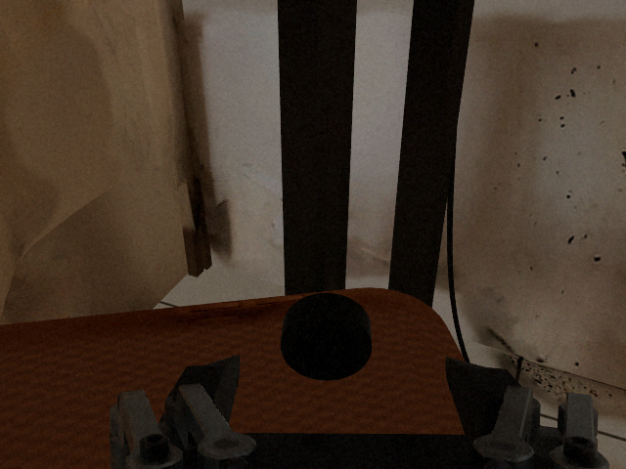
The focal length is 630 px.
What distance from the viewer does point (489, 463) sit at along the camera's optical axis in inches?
4.43

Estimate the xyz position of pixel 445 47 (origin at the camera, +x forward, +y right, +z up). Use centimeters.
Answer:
(41.8, 8.8, 12.5)

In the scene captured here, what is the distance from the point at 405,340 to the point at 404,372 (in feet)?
0.074

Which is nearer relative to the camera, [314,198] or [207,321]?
[207,321]

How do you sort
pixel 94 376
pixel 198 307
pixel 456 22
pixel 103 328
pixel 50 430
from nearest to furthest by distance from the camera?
1. pixel 50 430
2. pixel 94 376
3. pixel 103 328
4. pixel 198 307
5. pixel 456 22

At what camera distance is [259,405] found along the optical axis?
0.279 m

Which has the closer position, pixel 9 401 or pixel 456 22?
pixel 9 401

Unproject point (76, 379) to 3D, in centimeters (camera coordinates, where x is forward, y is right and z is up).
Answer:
(29.1, -11.0, -6.7)

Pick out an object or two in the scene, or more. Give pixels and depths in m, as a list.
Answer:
- black power cord [456,319]: 0.815 m
- small black wheel [334,341]: 0.278 m

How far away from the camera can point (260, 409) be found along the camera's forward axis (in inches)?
10.89

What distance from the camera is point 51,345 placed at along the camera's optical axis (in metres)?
0.310

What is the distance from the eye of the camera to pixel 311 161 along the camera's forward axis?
0.498 metres

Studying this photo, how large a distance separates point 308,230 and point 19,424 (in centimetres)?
30.4

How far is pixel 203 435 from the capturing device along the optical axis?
0.124 m

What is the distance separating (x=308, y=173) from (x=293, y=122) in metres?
0.044

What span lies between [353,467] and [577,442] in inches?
1.65

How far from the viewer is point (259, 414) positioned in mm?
274

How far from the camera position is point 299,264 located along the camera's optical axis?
0.557 m
